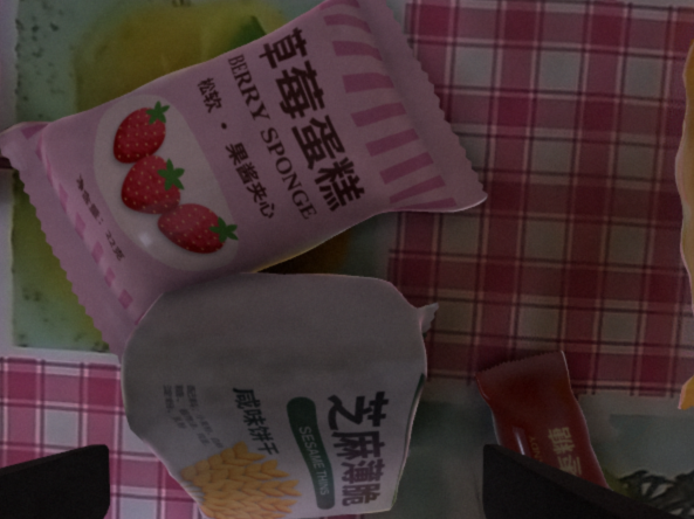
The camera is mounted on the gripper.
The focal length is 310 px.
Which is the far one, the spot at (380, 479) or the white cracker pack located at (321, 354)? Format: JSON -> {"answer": "spot at (380, 479)"}
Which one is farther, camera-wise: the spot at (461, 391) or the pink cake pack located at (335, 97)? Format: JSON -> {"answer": "spot at (461, 391)"}
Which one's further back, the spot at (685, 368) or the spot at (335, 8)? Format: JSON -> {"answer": "spot at (685, 368)"}
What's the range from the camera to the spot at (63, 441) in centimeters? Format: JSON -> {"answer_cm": 10.6}
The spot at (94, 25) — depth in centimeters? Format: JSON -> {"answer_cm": 9.8}
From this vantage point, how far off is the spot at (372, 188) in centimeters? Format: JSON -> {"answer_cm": 6.9}
